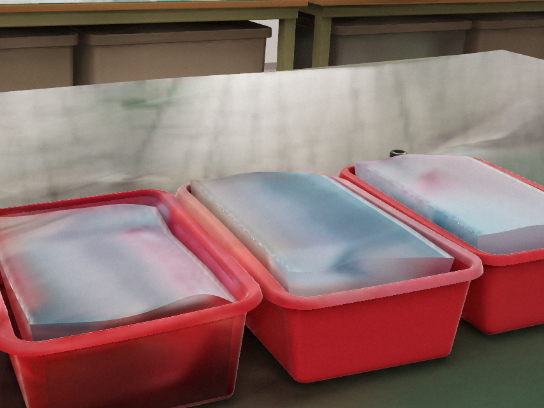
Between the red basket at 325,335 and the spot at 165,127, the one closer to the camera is the red basket at 325,335.
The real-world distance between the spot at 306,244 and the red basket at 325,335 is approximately 6.7 cm.
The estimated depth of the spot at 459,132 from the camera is 115.0 cm.
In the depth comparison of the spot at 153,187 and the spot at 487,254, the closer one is the spot at 487,254.
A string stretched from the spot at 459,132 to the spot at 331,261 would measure 66.1 cm.
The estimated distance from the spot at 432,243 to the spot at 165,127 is 58.0 cm.
